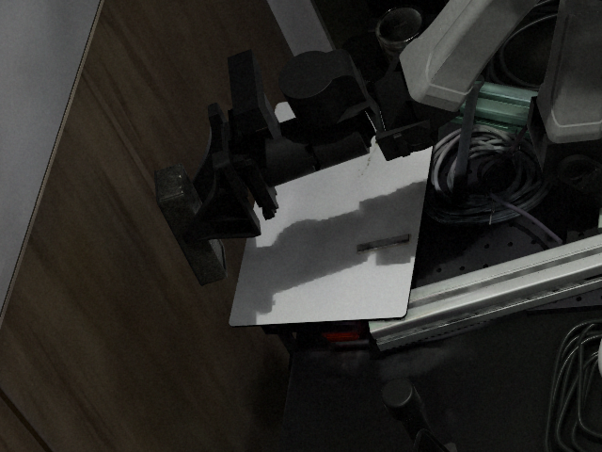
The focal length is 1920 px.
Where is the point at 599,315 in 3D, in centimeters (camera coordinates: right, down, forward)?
(30.5, 9.2, 196.6)

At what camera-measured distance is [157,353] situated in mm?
2578

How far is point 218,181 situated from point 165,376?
81.1 centimetres

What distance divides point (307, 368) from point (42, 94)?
505 mm

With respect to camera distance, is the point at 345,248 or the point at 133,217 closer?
the point at 345,248

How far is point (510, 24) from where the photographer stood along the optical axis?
5.769ft

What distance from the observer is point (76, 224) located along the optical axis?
7.771 ft

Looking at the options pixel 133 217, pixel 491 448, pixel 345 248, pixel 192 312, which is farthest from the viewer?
pixel 192 312

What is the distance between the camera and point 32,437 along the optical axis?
2249 mm

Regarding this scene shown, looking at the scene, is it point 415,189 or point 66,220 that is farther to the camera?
point 66,220

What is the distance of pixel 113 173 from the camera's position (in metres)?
2.468

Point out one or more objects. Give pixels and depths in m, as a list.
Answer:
- dark grey strap [457,192]: 2.070 m
- dark cable coil [584,379]: 1.915 m
- grey cable coil [509,151]: 2.064 m
- dark grey block [173,206]: 1.878 m

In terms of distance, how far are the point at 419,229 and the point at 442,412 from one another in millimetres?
200

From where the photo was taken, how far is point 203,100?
274.6cm

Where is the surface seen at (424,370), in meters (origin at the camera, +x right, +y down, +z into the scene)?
(0.128, 0.150, 1.997)

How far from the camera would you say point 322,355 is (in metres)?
2.050

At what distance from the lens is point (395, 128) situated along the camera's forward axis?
182.8 cm

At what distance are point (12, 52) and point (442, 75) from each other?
64.2 cm
